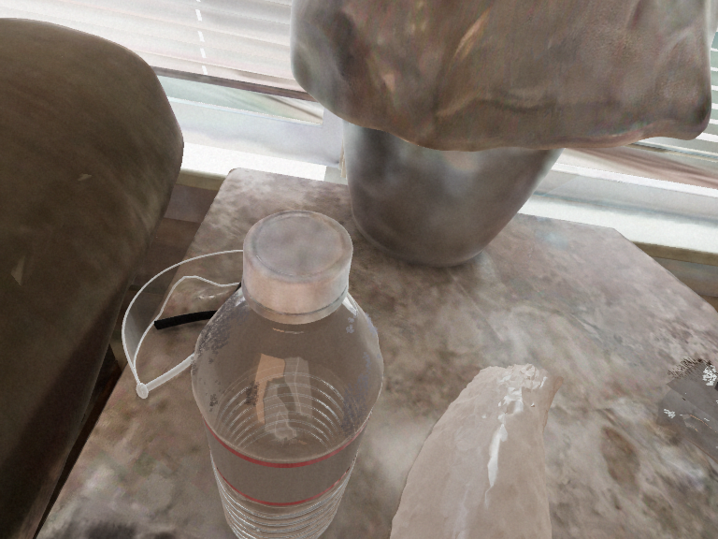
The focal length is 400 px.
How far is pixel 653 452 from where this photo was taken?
292 mm

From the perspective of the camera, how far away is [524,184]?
12.49 inches

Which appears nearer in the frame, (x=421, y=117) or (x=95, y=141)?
(x=421, y=117)

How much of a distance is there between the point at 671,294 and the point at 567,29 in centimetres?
34.8

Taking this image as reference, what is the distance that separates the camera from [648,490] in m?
0.27

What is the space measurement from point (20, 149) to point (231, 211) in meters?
0.19

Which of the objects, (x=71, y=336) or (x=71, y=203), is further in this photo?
(x=71, y=203)

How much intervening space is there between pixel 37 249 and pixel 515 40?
26.9cm

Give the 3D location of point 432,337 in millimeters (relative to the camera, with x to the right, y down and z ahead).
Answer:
(61, 56, 335)

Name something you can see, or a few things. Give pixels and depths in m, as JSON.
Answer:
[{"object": "eyeglasses", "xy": [149, 300], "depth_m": 0.286}]

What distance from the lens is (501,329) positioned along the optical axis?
0.35 metres

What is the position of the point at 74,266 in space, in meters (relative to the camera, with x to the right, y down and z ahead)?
(-0.155, -0.002, 0.219)

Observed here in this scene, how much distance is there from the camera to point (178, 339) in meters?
0.30

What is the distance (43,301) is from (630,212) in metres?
0.74

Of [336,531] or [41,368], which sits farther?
[336,531]

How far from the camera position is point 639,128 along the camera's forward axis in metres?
0.24

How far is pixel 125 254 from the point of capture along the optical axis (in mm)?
263

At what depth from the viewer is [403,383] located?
300 mm
